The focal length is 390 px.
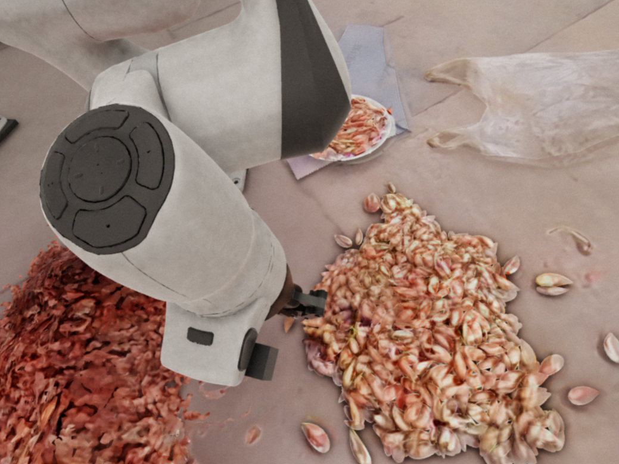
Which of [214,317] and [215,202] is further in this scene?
[214,317]

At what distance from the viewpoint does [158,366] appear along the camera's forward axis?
506 mm

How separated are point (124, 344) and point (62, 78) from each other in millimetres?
819

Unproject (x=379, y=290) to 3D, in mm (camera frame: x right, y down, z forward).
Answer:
(88, 73, 495)

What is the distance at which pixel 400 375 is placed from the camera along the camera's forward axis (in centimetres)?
44.6

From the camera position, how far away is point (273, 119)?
9.20 inches

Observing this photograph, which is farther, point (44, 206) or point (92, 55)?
point (92, 55)

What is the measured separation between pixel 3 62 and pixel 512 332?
1413 mm

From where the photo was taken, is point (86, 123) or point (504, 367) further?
point (504, 367)

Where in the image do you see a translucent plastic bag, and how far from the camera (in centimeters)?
(527,97), 60.8 centimeters

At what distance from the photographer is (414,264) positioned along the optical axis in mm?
515

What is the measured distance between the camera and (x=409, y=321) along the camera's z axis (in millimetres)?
469

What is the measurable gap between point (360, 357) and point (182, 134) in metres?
0.364

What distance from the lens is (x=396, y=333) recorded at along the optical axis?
0.465 meters

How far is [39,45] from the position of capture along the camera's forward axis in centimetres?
40.7

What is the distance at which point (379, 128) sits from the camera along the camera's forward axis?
0.664m

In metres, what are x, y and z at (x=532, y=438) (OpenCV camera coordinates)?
(0.227, 0.210, 0.413)

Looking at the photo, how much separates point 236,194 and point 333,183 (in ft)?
1.446
